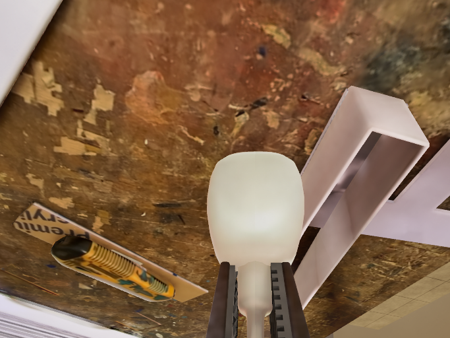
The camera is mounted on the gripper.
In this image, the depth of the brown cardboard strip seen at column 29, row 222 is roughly 29.8 centimeters.
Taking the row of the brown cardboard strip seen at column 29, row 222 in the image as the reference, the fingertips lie below it.
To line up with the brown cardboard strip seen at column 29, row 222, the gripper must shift left.
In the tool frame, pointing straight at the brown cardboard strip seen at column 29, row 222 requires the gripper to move down.
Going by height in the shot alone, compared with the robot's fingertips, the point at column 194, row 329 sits lower.
